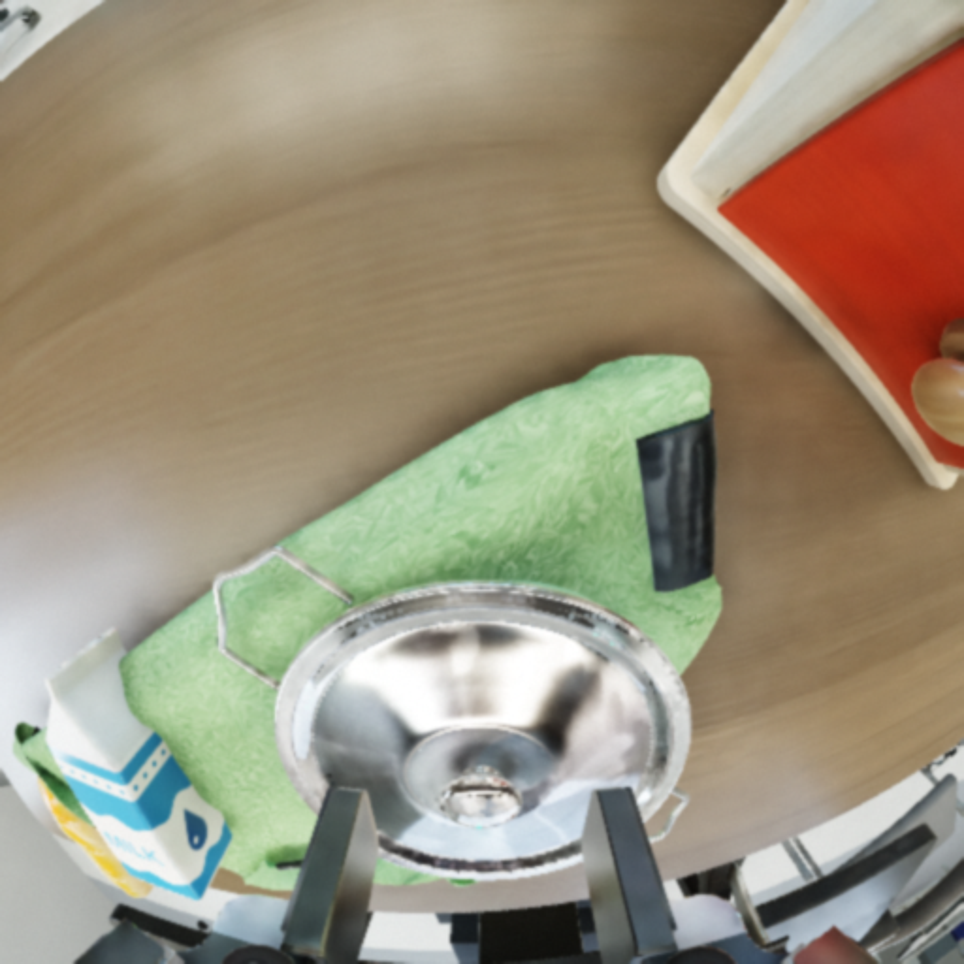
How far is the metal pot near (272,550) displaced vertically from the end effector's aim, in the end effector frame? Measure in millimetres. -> up by 51 mm
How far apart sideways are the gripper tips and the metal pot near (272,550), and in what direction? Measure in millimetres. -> left by 44 mm
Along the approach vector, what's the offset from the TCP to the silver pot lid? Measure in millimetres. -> 14 mm
